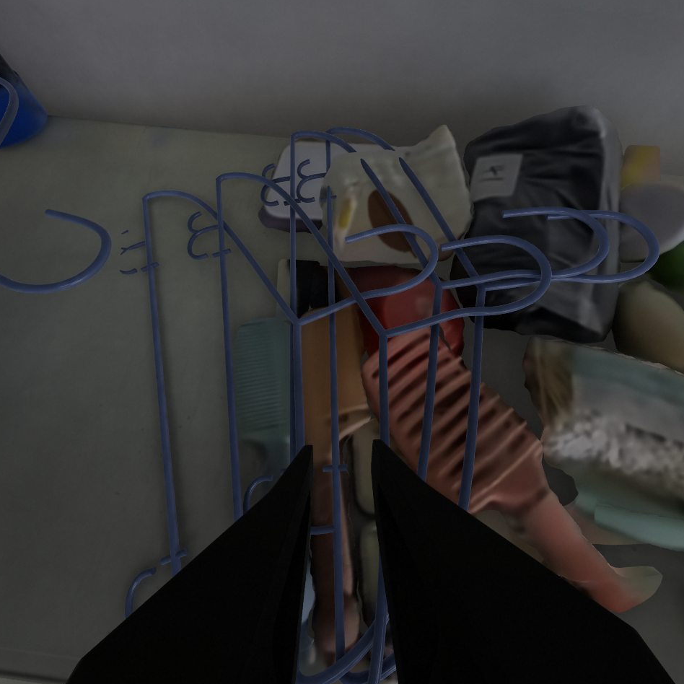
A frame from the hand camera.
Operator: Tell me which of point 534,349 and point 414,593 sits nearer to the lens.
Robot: point 414,593
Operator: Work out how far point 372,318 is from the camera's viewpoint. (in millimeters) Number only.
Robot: 205
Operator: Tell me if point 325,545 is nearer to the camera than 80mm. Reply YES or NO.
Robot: NO
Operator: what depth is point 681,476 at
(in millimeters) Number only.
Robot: 181
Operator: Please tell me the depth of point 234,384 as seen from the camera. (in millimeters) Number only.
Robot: 221
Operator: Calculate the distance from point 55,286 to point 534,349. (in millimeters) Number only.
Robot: 318
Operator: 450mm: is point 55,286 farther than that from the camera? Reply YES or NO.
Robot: NO
